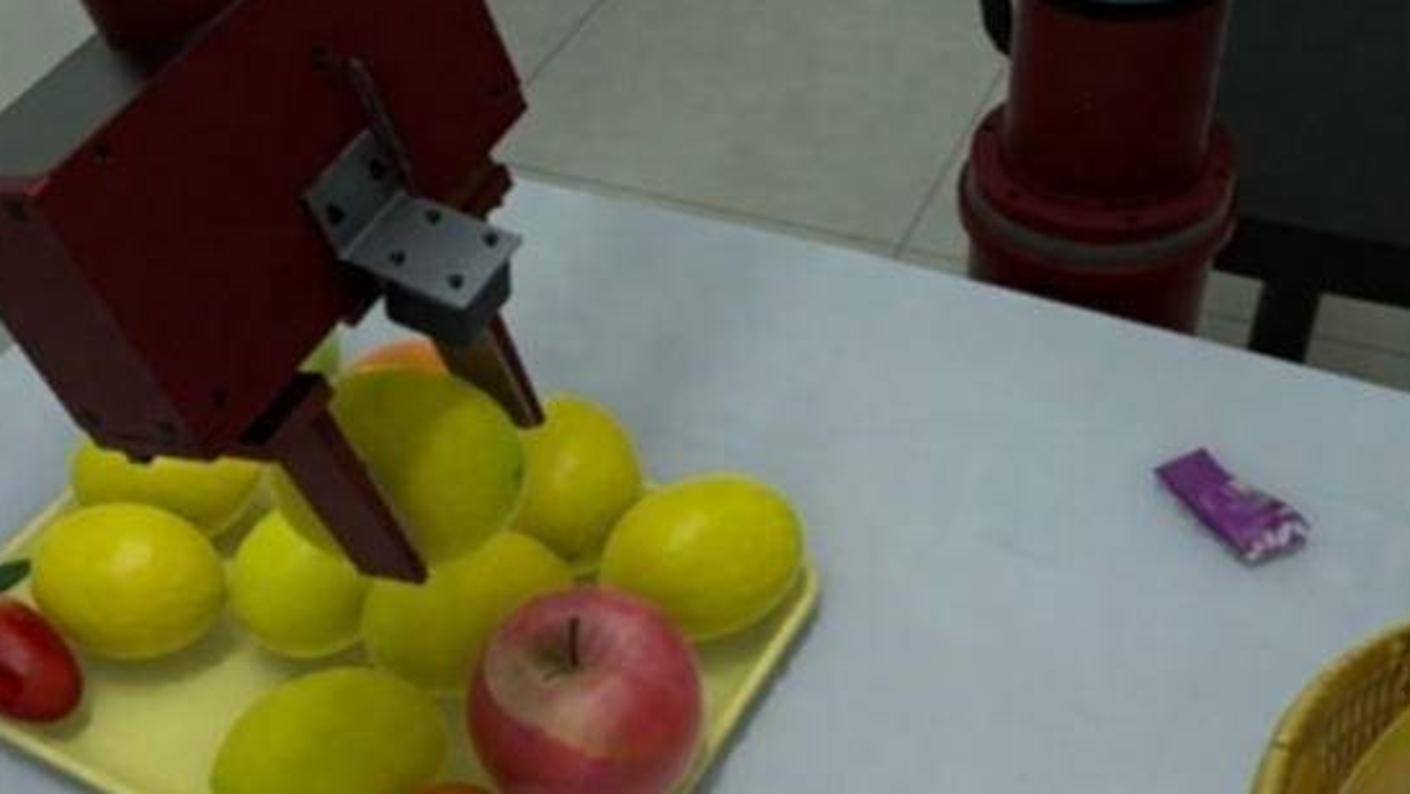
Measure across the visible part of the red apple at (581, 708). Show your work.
Real span ≈ 7.9 cm
Endpoints: (471, 745), (698, 669)
Span in the image = √((698 − 471)² + (745 − 669)²) = 239 px
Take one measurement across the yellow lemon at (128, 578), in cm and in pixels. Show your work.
Real span ≈ 5.8 cm
Endpoints: (128, 503), (128, 657)
Span in the image = 657 − 503 = 154 px
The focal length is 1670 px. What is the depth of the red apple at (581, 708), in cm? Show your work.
Distance from the camera = focal length × real span ÷ span in the image = 1670 × 7.9 ÷ 239 = 55.2 cm
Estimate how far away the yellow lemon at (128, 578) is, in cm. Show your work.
Distance from the camera = focal length × real span ÷ span in the image = 1670 × 5.8 ÷ 154 = 62.9 cm
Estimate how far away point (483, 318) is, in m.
0.401
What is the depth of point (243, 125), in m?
0.368
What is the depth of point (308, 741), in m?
0.549
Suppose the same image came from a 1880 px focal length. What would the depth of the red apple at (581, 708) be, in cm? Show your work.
Distance from the camera = focal length × real span ÷ span in the image = 1880 × 7.9 ÷ 239 = 62.1 cm
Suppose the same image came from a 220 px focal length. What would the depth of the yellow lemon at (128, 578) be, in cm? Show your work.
Distance from the camera = focal length × real span ÷ span in the image = 220 × 5.8 ÷ 154 = 8.3 cm
